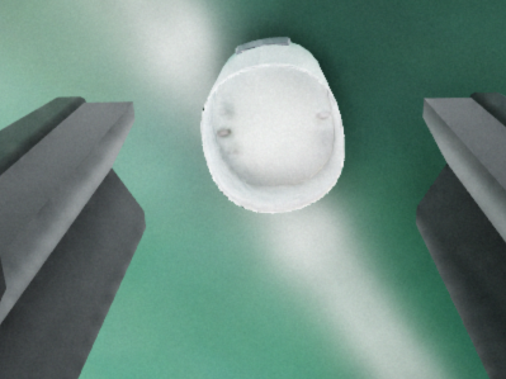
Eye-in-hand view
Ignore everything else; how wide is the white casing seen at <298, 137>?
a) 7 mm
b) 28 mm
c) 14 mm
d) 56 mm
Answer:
b) 28 mm
